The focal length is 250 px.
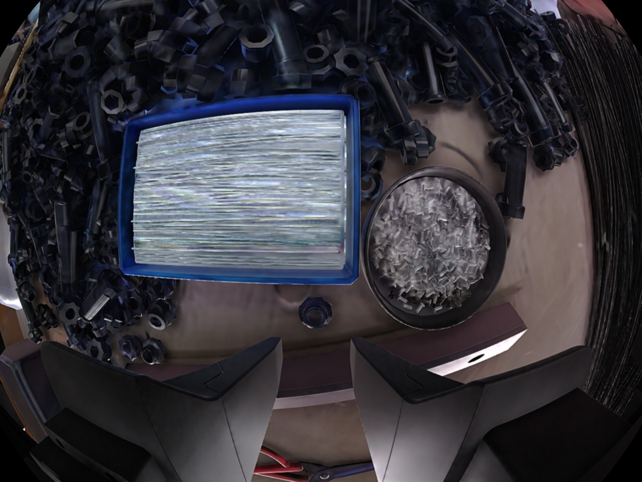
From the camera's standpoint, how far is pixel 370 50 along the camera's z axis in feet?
0.330

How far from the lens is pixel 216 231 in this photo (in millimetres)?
97

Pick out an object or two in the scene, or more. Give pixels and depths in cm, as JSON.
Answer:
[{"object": "dark scalloped ring", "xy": [313, 302], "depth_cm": 13.2}]

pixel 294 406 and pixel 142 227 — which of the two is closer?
pixel 142 227

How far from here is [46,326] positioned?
120 mm

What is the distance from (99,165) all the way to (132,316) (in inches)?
3.88

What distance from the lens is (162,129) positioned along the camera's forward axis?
0.095 meters

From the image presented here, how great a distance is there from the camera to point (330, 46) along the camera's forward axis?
9.8 centimetres

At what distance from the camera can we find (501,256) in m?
0.123

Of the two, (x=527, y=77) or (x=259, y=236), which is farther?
(x=527, y=77)

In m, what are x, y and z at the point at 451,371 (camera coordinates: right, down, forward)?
(0.084, 0.084, 0.135)

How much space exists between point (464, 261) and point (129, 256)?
17.8cm

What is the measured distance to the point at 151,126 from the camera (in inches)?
3.84

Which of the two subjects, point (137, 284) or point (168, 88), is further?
point (137, 284)

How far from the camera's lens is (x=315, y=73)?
0.340 feet

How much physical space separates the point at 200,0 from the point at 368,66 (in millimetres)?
86

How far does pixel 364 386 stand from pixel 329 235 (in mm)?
56

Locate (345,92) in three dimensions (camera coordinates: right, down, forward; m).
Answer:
(0.011, -0.068, 0.103)
